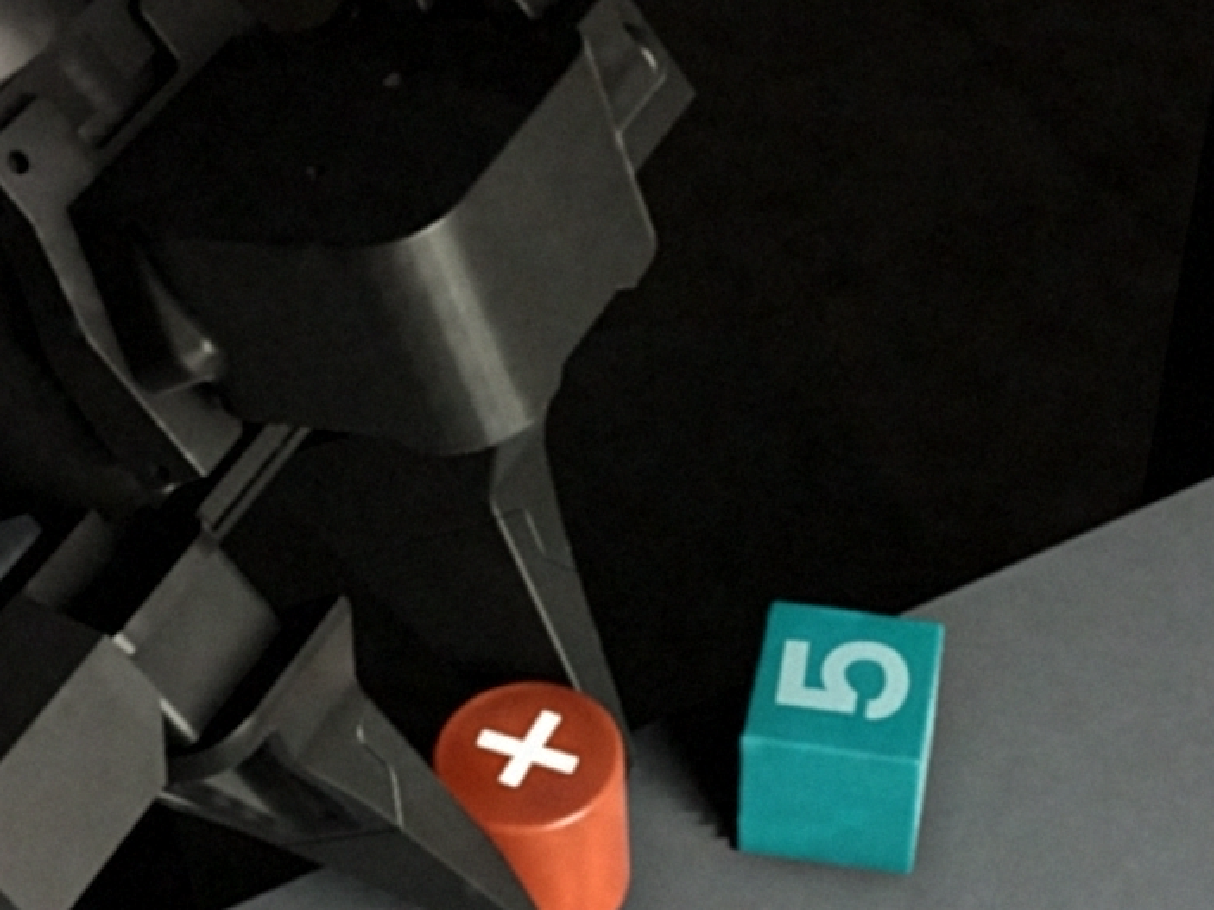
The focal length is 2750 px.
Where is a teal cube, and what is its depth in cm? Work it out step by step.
Location: (834, 783)
Endpoints: (818, 861), (852, 611)
Size in pixels = √((852 - 818)² + (861 - 611)²) = 252 px
Real size ≈ 4.1 cm
Depth = focal length × real size / size in pixels = 2750 × 4.1 / 252 = 44.7 cm
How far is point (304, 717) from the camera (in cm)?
36.8
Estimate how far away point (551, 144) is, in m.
0.33
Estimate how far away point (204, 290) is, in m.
0.33
